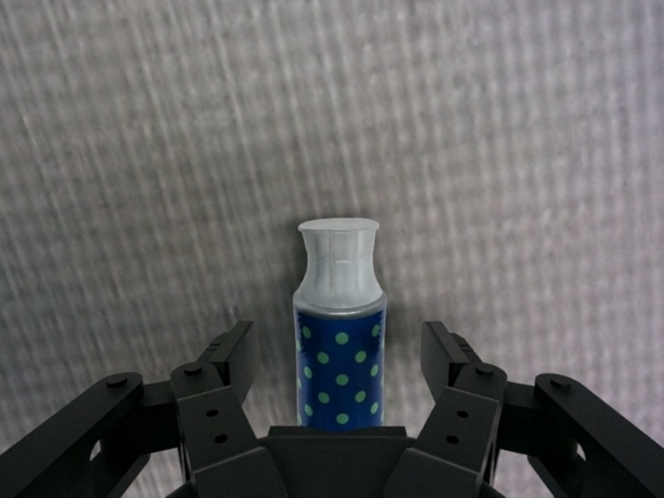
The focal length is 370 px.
What distance is the point at (415, 65) from the camera at?
Answer: 5.9 in
Would you say the point at (356, 265) lies more than 4 in from where the camera is? (yes/no)
Answer: yes
What is the distance between the camera and the point at (216, 241)?
Answer: 6.5 in
please estimate depth for the point at (627, 387)
Answer: 6.8 in
From where this photo was taken, how far away is the point at (476, 57)?
Answer: 5.8 in
Depth estimate for the point at (44, 180), please.
Answer: 6.4 in
What's the camera's distance to the point at (56, 233)?
Answer: 6.6 in
